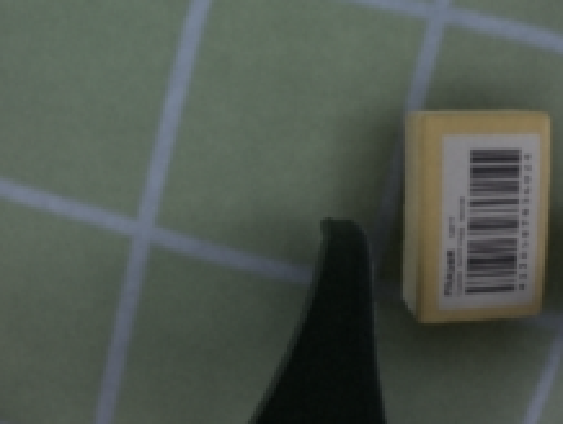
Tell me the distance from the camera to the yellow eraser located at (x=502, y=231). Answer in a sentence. The estimated depth of the yellow eraser located at (x=502, y=231) from the camera is 10.3 centimeters.
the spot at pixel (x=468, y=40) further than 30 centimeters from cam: no
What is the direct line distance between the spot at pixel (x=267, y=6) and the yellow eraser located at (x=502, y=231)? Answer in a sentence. As the crow flies, the spot at pixel (x=267, y=6) to the yellow eraser located at (x=502, y=231) is 5.3 centimeters.
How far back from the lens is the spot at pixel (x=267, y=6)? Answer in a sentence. The estimated depth of the spot at pixel (x=267, y=6) from the camera is 10.9 centimeters.
